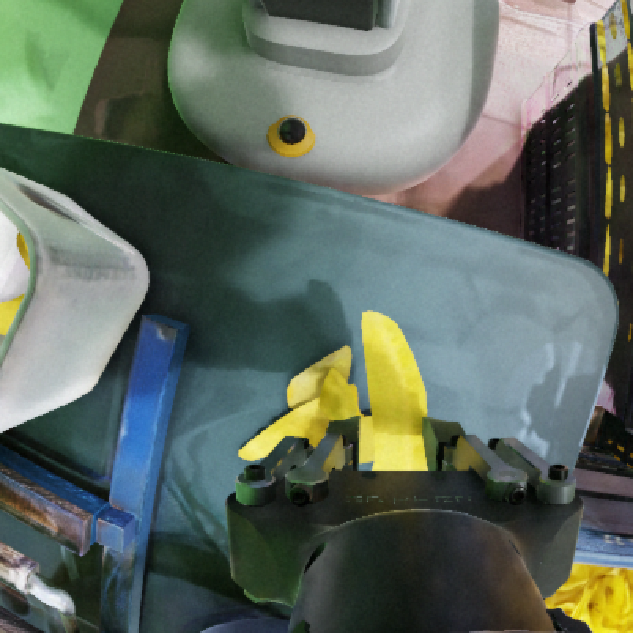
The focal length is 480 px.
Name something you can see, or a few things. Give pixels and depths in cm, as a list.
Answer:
- yellow curved strip (407, 392): 22.3 cm
- gray crate (619, 537): 37.6 cm
- white plastic container (81, 266): 21.3 cm

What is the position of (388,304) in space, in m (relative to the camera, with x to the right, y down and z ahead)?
(0.044, -0.007, 0.296)

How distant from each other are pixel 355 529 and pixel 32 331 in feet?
0.57

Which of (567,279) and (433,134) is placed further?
(433,134)

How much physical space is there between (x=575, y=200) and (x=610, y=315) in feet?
1.39

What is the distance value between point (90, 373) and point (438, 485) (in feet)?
0.80

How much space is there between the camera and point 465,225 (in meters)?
0.29

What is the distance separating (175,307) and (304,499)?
0.22m

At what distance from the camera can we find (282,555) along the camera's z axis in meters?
0.10

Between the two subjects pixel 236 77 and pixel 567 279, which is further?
pixel 236 77

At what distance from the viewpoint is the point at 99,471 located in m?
0.32

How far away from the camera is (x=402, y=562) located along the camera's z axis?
0.07m

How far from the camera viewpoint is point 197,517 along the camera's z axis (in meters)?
0.32

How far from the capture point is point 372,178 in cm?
71.5

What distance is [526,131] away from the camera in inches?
34.41

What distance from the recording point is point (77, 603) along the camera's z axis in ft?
1.09

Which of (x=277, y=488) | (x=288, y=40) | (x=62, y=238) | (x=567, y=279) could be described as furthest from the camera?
(x=288, y=40)

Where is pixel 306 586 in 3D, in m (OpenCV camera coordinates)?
(-0.003, 0.049, 0.079)
